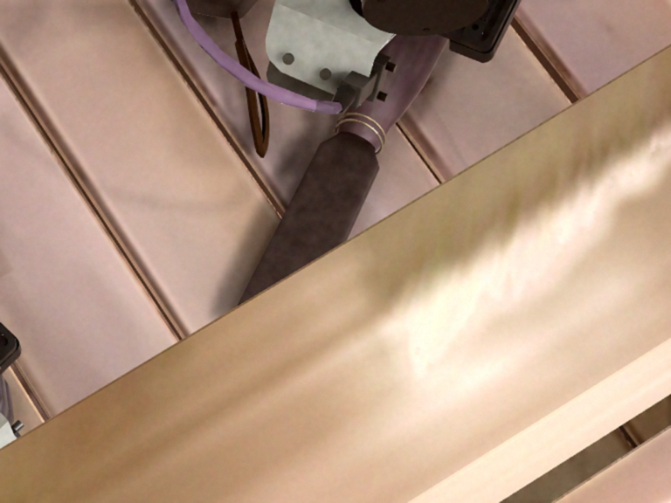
pixel (18, 147) distance to camera (meters) = 1.33
pixel (178, 191) camera range (meters) = 1.31
sensor-to-pixel (155, 315) distance (meters) = 1.28
pixel (8, 377) distance from lens (meters) = 1.27
pixel (202, 18) distance from viewpoint (meters) = 1.35
